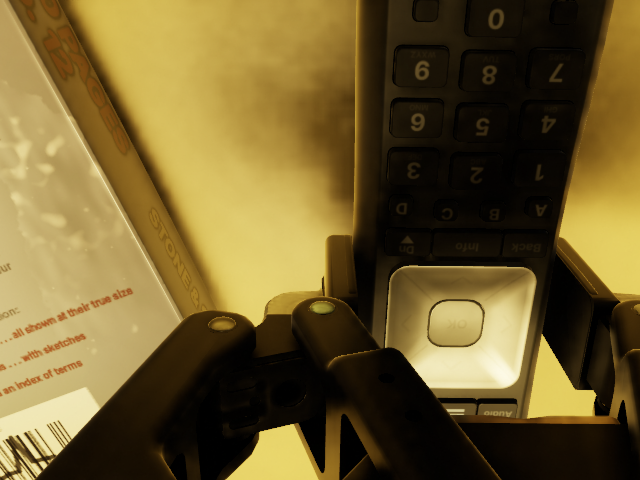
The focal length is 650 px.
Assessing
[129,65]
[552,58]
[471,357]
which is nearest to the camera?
[552,58]

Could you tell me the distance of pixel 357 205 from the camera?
144 millimetres

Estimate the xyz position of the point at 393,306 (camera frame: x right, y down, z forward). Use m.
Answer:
(0.017, 0.015, 0.145)

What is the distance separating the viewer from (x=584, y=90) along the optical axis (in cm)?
12.6

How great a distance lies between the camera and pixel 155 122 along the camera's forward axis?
18.1 centimetres

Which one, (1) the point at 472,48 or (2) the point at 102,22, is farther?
(2) the point at 102,22

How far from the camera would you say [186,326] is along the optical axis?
0.115m

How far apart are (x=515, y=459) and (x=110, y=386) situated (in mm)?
133

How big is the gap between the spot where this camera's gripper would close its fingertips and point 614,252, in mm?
63

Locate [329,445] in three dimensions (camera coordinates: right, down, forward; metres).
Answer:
(0.002, 0.034, 0.106)

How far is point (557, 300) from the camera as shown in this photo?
149mm

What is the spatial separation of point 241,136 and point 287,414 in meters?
0.089

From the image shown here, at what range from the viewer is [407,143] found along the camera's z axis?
130 mm

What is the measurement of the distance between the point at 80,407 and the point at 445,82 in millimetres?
141

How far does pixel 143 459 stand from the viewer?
0.084 metres

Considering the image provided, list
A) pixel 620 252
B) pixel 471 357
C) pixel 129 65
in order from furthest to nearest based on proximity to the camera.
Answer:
pixel 620 252, pixel 129 65, pixel 471 357

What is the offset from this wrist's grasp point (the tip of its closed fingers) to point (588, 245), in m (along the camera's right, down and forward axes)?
(0.050, -0.005, 0.025)

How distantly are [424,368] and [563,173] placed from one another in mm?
56

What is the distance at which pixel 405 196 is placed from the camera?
135 mm

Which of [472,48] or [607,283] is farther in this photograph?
[607,283]

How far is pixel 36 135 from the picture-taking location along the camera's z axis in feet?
0.510

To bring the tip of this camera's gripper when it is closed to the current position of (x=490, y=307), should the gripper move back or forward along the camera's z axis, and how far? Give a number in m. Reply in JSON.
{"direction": "back", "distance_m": 0.022}

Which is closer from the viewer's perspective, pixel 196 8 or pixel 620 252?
pixel 196 8

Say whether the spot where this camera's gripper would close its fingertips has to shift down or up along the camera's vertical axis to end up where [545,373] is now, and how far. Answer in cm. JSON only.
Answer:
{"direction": "down", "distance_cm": 3.8}

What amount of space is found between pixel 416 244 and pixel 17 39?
0.100 metres

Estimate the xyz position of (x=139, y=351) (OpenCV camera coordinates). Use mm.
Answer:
(-51, 31, 182)
